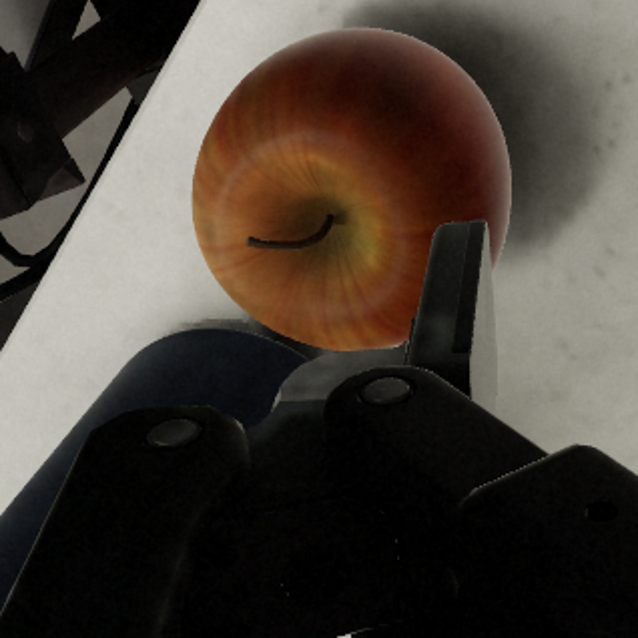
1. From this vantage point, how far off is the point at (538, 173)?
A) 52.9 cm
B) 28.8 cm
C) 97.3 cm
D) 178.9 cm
B
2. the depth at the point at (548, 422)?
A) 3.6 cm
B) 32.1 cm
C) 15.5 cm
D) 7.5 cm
B
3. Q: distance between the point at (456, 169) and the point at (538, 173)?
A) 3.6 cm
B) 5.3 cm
B
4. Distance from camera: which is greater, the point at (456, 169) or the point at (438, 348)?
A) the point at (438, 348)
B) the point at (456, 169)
B
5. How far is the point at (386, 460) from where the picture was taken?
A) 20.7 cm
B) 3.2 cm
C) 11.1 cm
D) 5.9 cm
C
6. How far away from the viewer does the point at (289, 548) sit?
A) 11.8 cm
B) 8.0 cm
A
